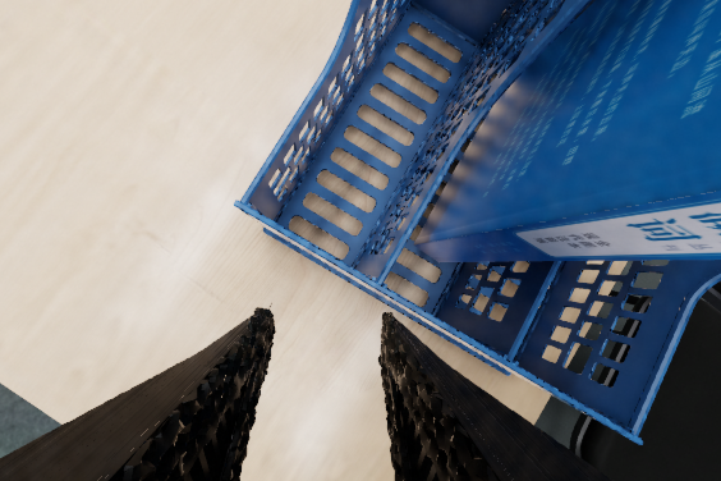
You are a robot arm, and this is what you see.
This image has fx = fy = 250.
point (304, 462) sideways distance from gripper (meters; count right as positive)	-0.021
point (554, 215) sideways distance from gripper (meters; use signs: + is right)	+0.079
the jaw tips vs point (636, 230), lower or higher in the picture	lower
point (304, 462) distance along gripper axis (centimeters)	4.0
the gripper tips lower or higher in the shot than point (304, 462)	higher
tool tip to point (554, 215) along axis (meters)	0.012
